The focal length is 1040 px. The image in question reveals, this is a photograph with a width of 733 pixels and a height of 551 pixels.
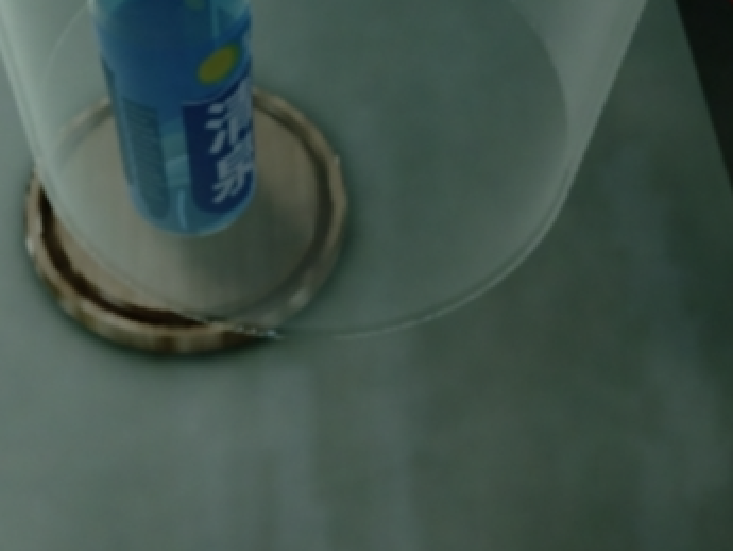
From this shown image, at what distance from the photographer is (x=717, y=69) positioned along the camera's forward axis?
1.65 m

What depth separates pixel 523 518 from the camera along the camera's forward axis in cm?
48.9

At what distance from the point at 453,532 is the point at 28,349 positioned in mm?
224

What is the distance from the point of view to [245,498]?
1.584ft

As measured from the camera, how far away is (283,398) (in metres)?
0.51

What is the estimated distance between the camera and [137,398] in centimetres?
50.3

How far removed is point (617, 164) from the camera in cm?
59.7

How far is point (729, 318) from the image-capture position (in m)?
0.55

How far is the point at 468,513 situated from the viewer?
488 millimetres

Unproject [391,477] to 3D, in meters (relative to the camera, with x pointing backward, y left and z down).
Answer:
(-0.494, -0.011, 0.094)

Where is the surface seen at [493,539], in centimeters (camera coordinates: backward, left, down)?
(-48.3, -5.7, 11.9)

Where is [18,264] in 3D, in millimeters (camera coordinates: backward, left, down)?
(-535, 183, -6)

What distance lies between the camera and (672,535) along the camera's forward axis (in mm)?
490
